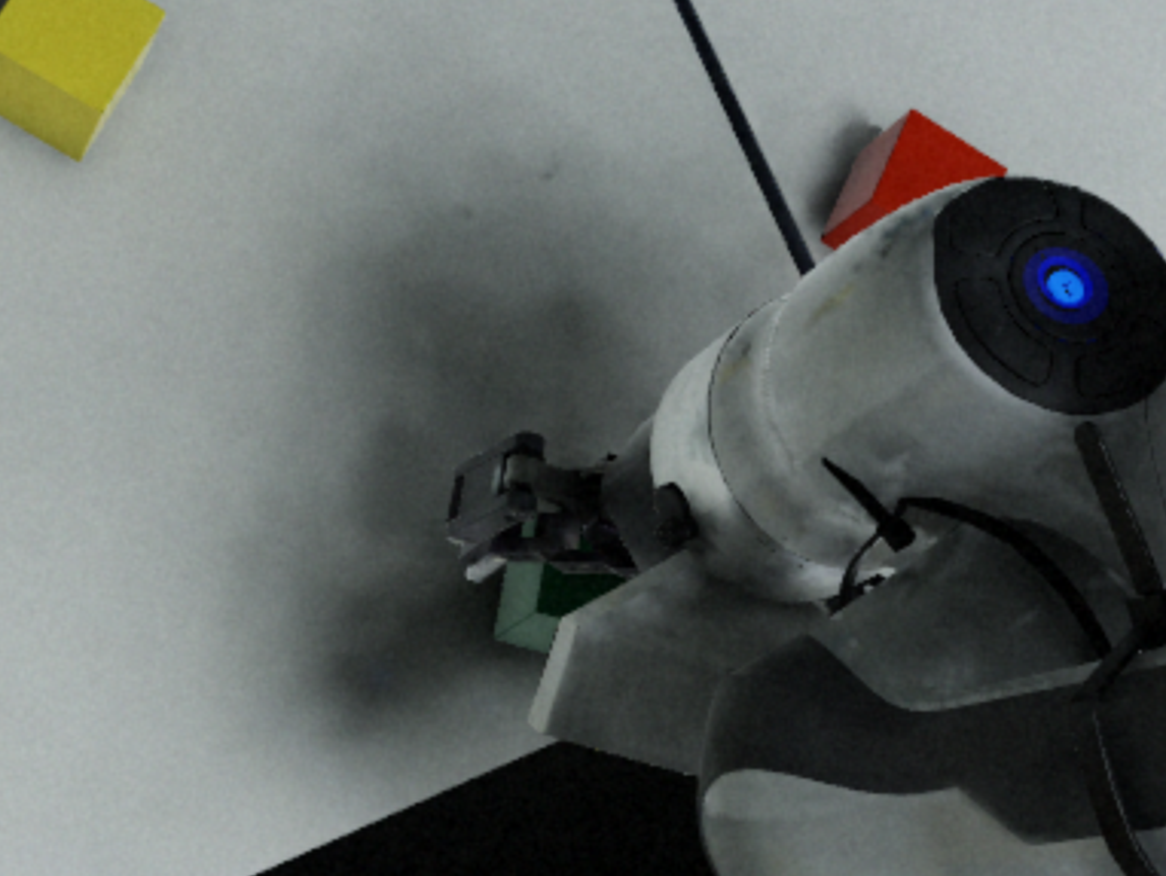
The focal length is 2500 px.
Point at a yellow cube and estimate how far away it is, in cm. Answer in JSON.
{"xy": [96, 19], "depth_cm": 91.3}
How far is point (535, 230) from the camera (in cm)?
101.3
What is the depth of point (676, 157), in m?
1.05
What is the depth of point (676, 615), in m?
0.76
